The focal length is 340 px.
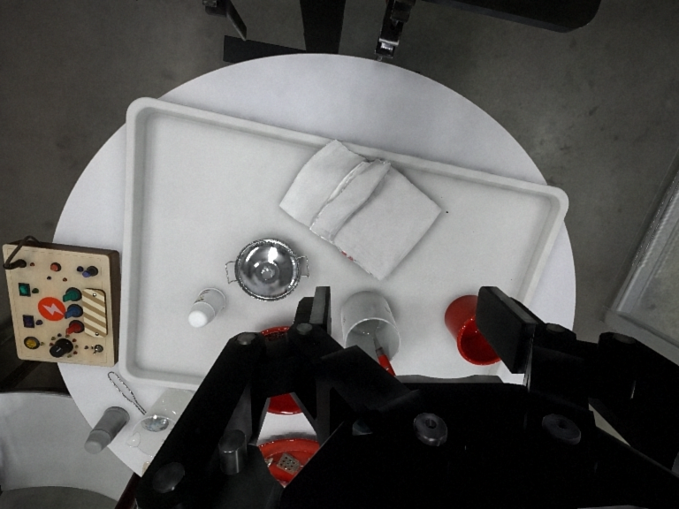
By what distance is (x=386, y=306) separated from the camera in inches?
21.33

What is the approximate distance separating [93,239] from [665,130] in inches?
70.09

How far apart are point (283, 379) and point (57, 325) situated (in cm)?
60.7

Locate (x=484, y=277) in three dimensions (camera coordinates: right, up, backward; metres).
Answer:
(0.242, -0.038, -0.574)

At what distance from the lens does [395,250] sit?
20.54 inches

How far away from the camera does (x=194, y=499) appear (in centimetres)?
6.3

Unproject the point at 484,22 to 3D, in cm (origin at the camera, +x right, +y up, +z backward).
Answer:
(47.3, 76.0, -112.3)

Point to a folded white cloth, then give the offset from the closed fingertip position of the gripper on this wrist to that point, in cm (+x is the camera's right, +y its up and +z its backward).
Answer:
(359,214), offset (-0.1, 8.2, -34.4)

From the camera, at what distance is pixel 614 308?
4.647ft

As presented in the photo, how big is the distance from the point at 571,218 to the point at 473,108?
1088 mm

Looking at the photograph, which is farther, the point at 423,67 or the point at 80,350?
the point at 423,67

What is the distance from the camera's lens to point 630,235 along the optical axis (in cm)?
136.3

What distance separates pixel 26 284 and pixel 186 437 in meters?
0.621

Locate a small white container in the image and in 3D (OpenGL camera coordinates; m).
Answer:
[202,315], at (-0.197, -0.087, -0.494)

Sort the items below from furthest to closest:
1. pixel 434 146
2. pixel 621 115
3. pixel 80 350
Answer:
pixel 621 115 → pixel 80 350 → pixel 434 146

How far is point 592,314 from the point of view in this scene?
1457mm

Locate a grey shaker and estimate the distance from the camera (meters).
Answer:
(110, 423), 0.588 meters

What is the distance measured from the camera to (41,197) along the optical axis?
1.212 meters

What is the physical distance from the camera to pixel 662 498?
2.50 inches

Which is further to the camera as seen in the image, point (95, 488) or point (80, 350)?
point (95, 488)
